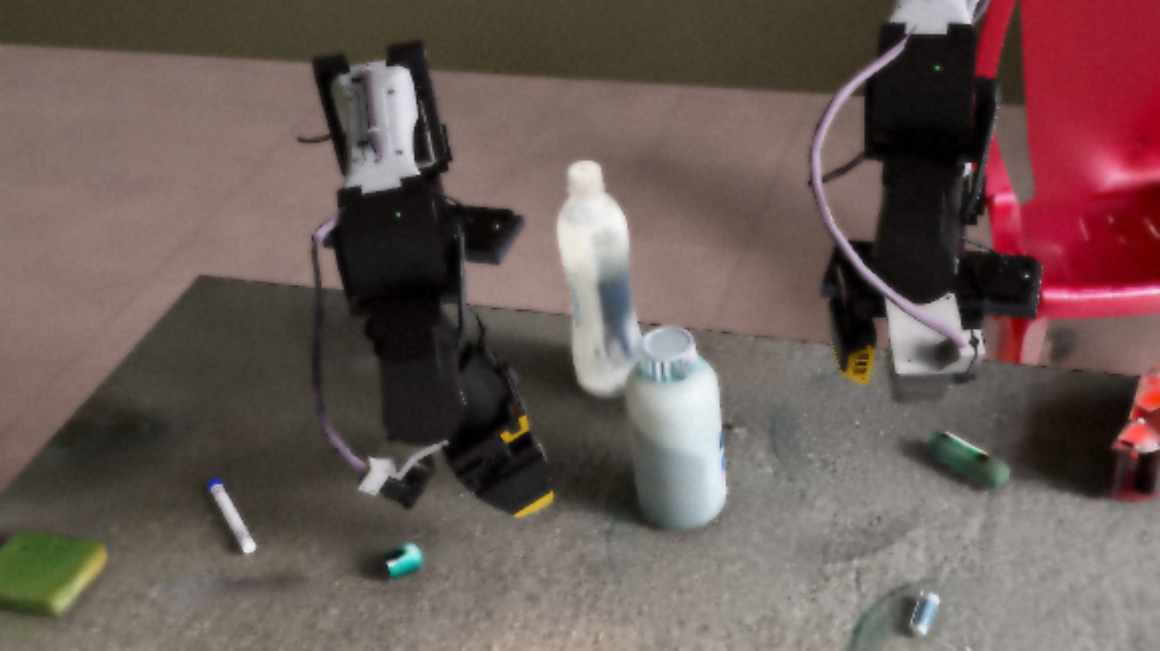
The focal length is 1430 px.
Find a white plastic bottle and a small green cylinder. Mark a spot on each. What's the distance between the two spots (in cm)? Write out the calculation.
White plastic bottle: at (614, 340), depth ~ 128.5 cm
Small green cylinder: at (955, 449), depth ~ 120.2 cm
Gap across the image ~ 30.5 cm
Depth gap = 128.5 - 120.2 = 8.3 cm
Total distance = sqrt(gap across the image**2 + depth gap**2) = sqrt(30.5**2 + 8.3**2) = 31.6 cm
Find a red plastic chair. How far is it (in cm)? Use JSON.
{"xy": [1112, 129], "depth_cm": 228.7}
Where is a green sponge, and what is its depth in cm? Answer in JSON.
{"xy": [33, 579], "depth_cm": 116.5}
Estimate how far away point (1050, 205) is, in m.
2.289
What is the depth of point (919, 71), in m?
0.958
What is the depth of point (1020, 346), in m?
2.097
